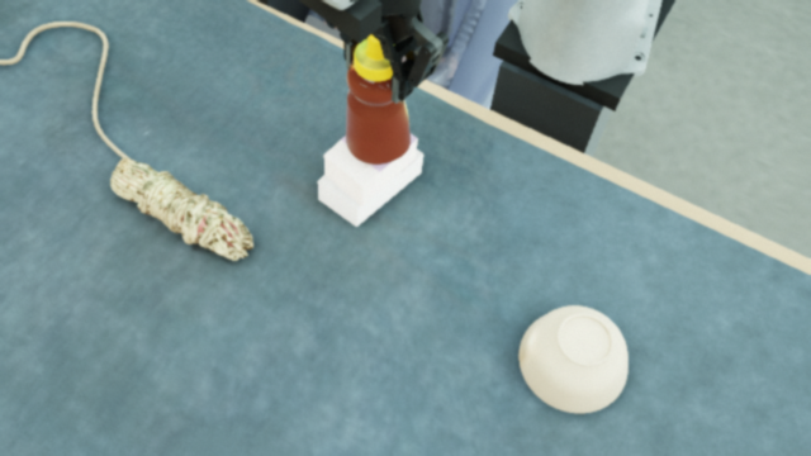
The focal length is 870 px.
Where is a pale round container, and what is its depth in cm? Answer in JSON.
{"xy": [572, 374], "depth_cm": 85.0}
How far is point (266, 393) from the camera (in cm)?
87.0
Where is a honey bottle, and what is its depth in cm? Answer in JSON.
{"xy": [369, 100], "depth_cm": 82.9}
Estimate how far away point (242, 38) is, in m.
1.106
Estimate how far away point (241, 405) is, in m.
0.862
